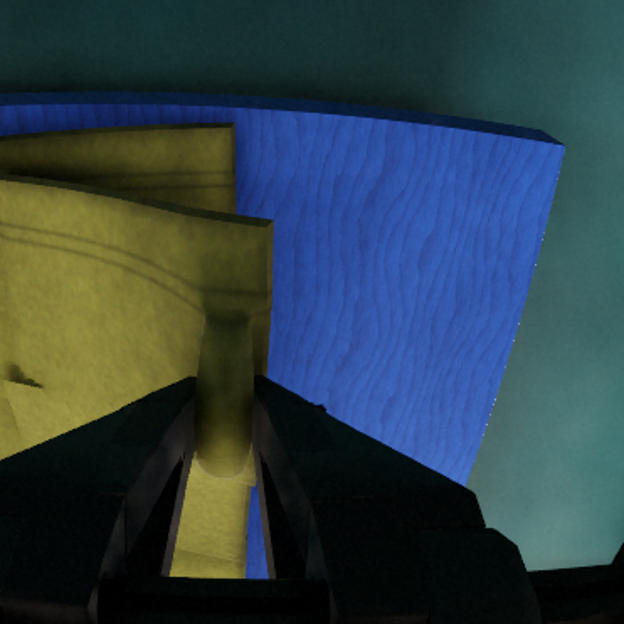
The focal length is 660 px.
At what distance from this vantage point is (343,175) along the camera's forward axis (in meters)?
0.199

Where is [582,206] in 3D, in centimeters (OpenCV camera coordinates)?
(12.5, -5.0, 28.8)

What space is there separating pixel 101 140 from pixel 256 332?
3.09 inches

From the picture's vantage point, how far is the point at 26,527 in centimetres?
7.5

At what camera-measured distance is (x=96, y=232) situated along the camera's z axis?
164 mm

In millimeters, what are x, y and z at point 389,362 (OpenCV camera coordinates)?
(28, 18, 234)

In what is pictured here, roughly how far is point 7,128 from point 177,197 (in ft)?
0.186

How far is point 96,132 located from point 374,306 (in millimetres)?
106

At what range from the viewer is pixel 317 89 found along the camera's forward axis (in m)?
0.253

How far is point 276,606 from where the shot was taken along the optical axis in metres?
0.084

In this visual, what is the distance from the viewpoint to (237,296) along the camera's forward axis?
0.148 metres

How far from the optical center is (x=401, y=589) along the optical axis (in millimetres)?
73

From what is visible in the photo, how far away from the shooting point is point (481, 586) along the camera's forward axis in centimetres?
7.4

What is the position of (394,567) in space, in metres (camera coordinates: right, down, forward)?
(0.010, 0.031, 0.076)

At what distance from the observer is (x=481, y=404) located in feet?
0.813
